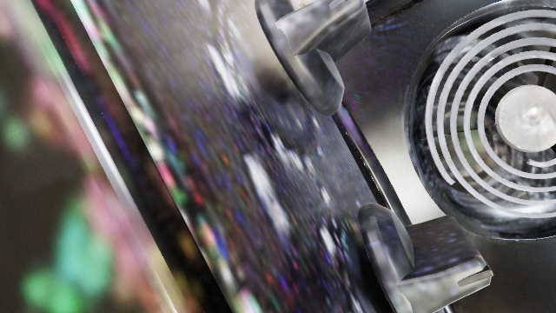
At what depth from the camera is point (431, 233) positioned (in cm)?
11.0

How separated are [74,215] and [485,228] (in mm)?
363

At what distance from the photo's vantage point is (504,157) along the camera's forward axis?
342mm

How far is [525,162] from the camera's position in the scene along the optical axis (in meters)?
0.339

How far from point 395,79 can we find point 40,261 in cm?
32.0

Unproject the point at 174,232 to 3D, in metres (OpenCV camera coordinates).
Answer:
(-0.014, 0.010, 0.046)

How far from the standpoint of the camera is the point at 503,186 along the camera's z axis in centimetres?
33.9

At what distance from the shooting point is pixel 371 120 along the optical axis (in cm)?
32.1

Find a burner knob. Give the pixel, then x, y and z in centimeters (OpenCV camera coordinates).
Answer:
(399, 255), at (3.2, 2.6, 9.1)

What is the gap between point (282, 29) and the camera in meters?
0.089

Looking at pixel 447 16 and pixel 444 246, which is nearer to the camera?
pixel 444 246

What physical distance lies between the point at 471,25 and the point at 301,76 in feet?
1.013

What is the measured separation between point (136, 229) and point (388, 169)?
0.303m

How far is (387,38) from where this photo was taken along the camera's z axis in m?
0.320

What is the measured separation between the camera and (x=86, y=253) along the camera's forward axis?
4.3 centimetres

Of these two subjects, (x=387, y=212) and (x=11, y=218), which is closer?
(x=11, y=218)

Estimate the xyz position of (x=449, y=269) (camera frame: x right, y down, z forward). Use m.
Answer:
(0.042, 0.028, 0.085)
